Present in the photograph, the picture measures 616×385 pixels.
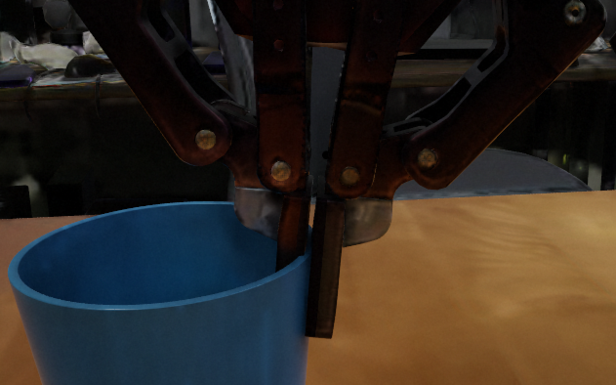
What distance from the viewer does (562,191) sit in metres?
1.426

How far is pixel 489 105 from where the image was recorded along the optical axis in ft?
0.675

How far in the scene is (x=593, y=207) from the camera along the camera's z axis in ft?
2.047

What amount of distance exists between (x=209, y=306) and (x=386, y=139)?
5.8cm

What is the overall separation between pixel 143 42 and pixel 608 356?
0.281 m

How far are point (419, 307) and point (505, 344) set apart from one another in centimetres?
5.9

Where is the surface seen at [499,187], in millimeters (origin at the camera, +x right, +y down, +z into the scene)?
(306, -9, 1410)

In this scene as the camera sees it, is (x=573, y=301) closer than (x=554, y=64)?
No

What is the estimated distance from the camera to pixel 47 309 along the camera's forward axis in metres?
0.205

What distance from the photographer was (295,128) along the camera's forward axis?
0.210 meters

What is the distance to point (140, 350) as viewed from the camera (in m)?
0.202

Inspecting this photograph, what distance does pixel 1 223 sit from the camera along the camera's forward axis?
24.80 inches

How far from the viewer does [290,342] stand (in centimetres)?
22.2

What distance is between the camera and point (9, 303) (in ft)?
1.596

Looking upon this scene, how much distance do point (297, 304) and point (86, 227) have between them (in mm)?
74

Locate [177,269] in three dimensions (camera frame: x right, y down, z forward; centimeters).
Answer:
(-3.9, 2.3, 27.3)

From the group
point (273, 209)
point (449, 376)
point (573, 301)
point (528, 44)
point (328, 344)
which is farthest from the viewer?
point (573, 301)

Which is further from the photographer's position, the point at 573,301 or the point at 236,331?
the point at 573,301

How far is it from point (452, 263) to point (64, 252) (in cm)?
31.1

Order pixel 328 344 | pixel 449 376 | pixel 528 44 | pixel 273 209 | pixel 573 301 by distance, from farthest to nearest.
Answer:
pixel 573 301
pixel 328 344
pixel 449 376
pixel 273 209
pixel 528 44

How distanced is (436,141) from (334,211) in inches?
1.20

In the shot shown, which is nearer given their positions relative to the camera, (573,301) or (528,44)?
(528,44)

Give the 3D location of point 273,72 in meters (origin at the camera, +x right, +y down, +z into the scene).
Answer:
(-0.008, -0.027, 0.202)
